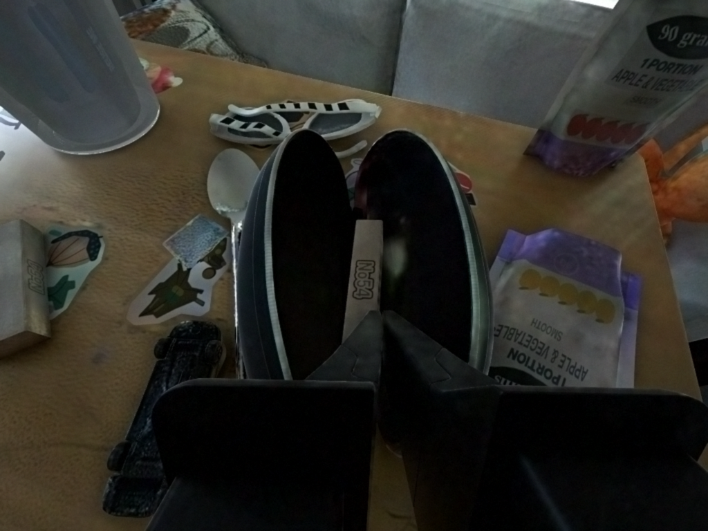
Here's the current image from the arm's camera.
jaw tips to the point at column 296, row 123 forward along the gripper's pointing direction - 17 centimeters
alignment offset from the gripper axis to the white sunglasses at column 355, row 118 - Left 1 centimeter, up 9 centimeters
the point at column 579, row 65 L/R of the jaws - Right
the point at column 579, row 65 observed depth - 17 centimeters
left or right from the jaws to the point at column 30, row 198 - Left
planar TCP move to the point at column 296, row 123 - Left 6 centimeters, up 9 centimeters
end effector to the point at column 30, row 198 axial - 10 centimeters
the white sunglasses ahead of fingertips along the gripper's pointing direction - 15 centimeters
